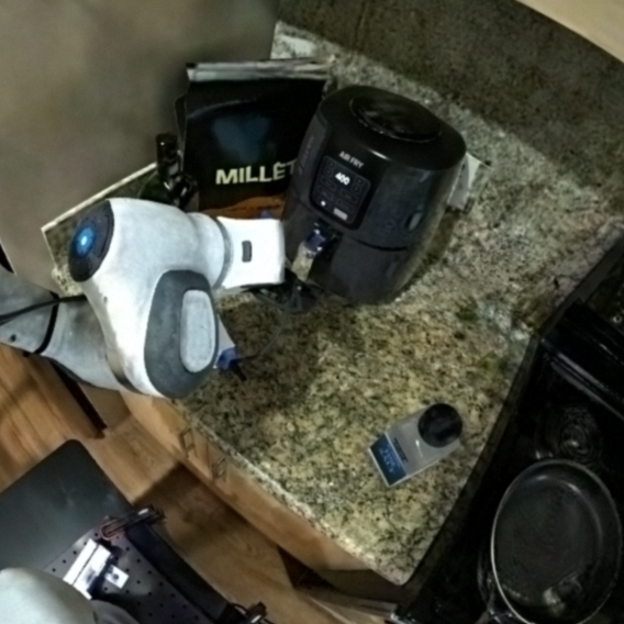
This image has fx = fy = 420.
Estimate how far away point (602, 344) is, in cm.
67.5
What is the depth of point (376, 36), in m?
0.695
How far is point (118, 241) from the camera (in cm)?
29.4
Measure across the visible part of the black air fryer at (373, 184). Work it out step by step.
Physical size ≈ 25.8 cm
Endpoints: (299, 147), (441, 218)
Size in the image = √((441 − 299)² + (218 − 147)²) = 159 px
